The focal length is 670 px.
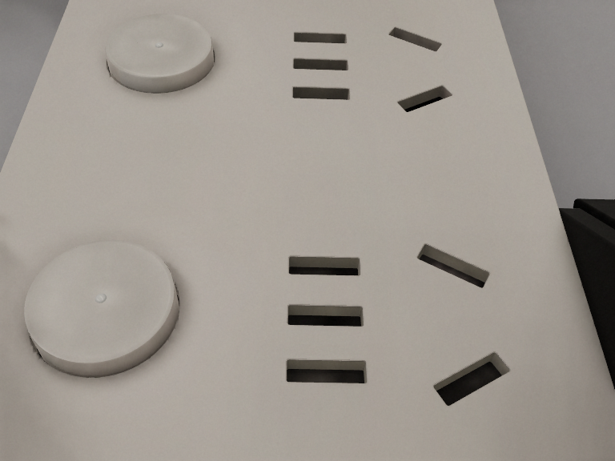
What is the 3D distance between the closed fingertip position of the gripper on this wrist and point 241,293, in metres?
0.015

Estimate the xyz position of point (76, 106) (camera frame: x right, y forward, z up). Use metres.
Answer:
(-0.030, 0.088, 0.016)

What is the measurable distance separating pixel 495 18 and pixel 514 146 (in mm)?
29

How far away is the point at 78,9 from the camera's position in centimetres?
10.2

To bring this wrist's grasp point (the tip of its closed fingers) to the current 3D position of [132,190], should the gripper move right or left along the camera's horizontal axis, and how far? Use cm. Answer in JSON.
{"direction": "left", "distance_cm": 1.7}

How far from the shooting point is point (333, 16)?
10.3 cm

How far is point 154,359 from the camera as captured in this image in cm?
6.5

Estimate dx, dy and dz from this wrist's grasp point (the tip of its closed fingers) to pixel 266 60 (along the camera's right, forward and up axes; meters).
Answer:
(-0.002, 0.011, 0.034)

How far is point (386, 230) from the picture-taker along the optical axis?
0.077m

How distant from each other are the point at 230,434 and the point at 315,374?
0.036 feet

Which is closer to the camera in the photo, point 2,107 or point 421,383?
point 421,383

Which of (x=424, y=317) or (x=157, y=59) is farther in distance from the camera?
(x=157, y=59)

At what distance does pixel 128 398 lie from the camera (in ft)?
0.205

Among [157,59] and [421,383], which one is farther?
[157,59]

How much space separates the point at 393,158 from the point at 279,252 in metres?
0.021

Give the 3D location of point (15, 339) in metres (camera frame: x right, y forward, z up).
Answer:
(-0.029, 0.066, -0.011)

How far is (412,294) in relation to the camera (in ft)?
0.234

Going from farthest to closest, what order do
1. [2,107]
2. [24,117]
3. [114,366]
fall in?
[2,107] → [24,117] → [114,366]

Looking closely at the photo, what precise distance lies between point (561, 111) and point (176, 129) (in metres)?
0.108

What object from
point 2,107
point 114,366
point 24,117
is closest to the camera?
point 114,366

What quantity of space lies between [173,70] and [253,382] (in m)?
0.046

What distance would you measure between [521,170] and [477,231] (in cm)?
1.2

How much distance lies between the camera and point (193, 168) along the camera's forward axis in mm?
82

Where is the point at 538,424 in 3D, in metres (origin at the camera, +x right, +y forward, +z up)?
(0.022, 0.062, -0.018)

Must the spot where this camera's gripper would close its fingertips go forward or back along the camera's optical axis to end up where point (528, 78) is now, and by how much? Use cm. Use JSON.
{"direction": "forward", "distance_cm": 8.4}

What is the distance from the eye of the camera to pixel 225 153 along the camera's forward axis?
0.274ft

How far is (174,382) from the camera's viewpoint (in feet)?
0.209
